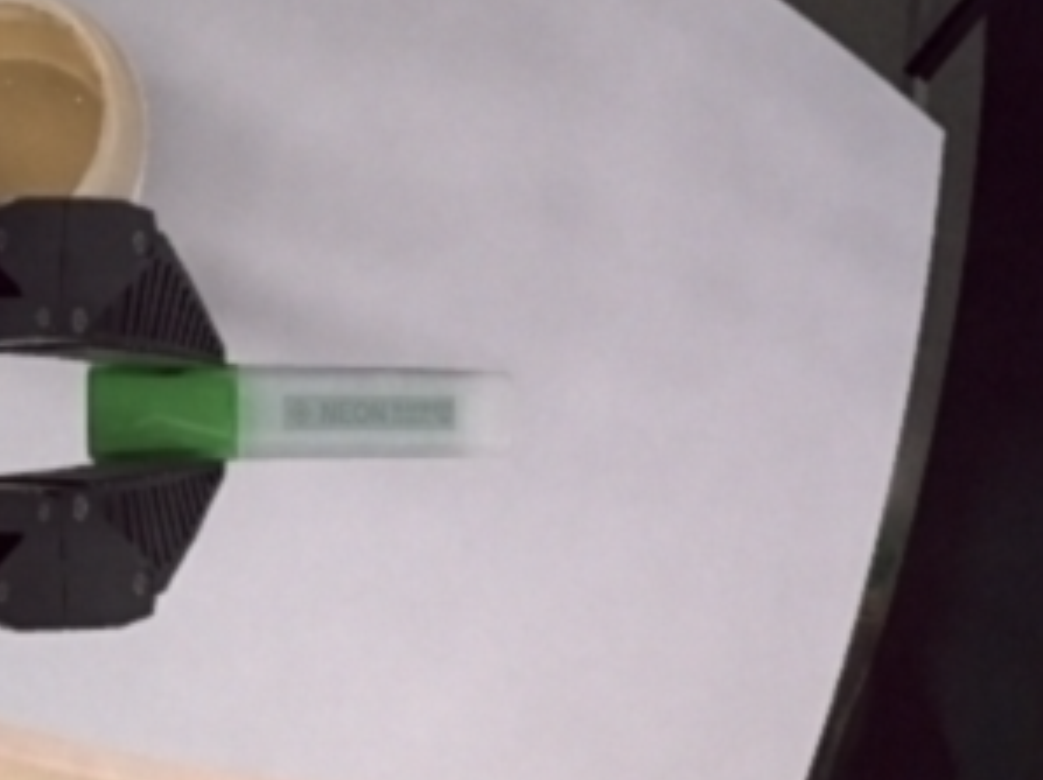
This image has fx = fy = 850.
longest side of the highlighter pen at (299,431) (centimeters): 7.3
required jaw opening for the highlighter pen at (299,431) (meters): 0.023
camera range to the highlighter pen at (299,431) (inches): 8.2
